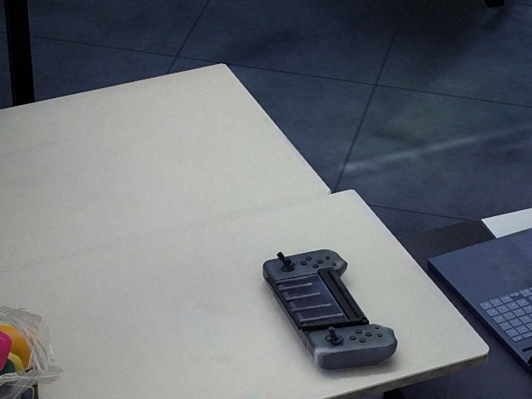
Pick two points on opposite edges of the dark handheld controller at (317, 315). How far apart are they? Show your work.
Actual size: about 8.9 cm
Edge pixels: (295, 331), (350, 293)
Size in pixels = sqrt((350 - 295)^2 + (331 - 293)^2) = 67 px
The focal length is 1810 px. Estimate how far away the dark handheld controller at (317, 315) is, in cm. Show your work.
Depth = focal length * actual size / size in pixels = 1810 * 8.9 / 67 = 240.4 cm
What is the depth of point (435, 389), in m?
2.548
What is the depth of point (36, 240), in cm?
253.7
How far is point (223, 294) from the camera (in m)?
2.451
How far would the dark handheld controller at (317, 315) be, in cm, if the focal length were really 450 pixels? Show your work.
Depth = focal length * actual size / size in pixels = 450 * 8.9 / 67 = 59.8 cm
